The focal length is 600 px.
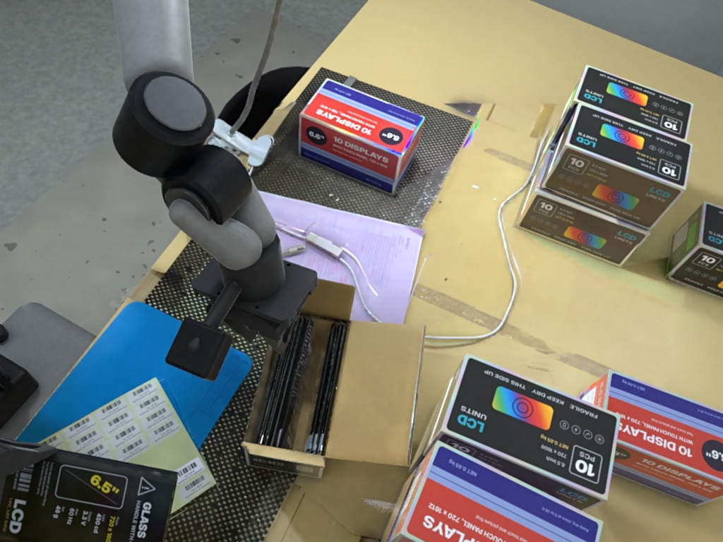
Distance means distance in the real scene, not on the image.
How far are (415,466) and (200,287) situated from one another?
1.168ft

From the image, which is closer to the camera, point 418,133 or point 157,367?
point 157,367

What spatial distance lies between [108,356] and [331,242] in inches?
13.94

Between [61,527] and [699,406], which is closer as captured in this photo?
[61,527]

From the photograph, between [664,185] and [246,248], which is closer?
[246,248]

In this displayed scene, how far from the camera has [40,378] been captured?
4.335 ft

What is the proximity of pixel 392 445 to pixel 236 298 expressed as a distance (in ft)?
0.871

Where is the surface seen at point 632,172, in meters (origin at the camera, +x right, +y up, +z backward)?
(0.377, 0.137, -0.832)

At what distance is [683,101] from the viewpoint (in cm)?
92.2

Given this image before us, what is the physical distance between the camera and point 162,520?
54.3 centimetres

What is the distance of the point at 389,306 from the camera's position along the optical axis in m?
0.886

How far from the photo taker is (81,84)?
2.086 metres

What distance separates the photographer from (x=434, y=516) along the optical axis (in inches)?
21.96

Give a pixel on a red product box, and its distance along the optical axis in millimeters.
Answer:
[336, 111], 959 millimeters

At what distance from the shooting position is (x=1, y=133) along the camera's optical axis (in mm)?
1934

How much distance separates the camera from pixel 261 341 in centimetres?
83.8

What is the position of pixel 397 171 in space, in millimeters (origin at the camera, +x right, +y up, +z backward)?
(58, 158, -952)

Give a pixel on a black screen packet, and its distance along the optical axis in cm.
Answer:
(283, 375), 71.5 cm

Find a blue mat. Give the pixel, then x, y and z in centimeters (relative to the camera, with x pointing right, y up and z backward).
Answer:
(129, 351), at (-31.2, -10.8, -80.7)

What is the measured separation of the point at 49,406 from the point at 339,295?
394 mm

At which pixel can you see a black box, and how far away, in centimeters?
(642, 181), 83.7 centimeters
